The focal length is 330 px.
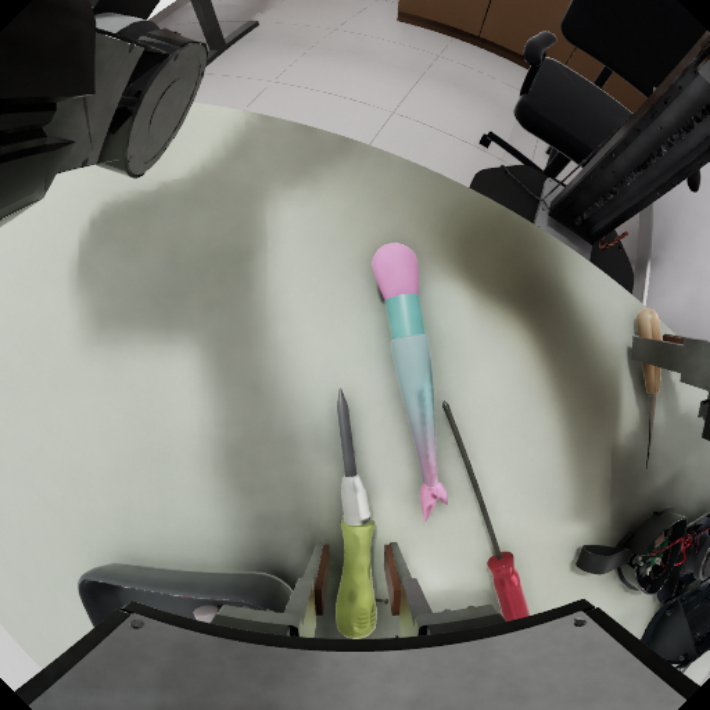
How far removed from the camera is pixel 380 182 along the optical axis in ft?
0.62

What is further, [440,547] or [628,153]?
[628,153]

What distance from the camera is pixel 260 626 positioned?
0.07 metres

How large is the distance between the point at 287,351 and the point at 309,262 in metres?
0.05

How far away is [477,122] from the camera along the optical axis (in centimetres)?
105.7

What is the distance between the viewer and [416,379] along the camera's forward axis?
157 millimetres

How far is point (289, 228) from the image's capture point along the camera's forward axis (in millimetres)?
186

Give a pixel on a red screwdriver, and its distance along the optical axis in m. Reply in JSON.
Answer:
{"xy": [511, 599], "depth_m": 0.144}

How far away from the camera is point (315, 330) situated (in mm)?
179

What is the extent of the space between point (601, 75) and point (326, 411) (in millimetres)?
1318

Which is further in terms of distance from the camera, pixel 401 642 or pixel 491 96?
pixel 491 96

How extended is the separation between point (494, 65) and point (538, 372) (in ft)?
6.09

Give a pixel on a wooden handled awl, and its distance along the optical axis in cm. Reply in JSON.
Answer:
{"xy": [653, 387], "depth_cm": 16.4}

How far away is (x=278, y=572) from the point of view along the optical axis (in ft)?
0.53

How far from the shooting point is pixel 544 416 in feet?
0.57

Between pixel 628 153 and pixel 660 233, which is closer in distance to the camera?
pixel 628 153

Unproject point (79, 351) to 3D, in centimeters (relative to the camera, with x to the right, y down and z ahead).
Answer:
(-19.5, -0.2, 17.7)

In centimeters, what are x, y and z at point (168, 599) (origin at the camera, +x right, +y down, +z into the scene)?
(-12.4, 16.3, 15.2)

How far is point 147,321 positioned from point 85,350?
6.1 cm
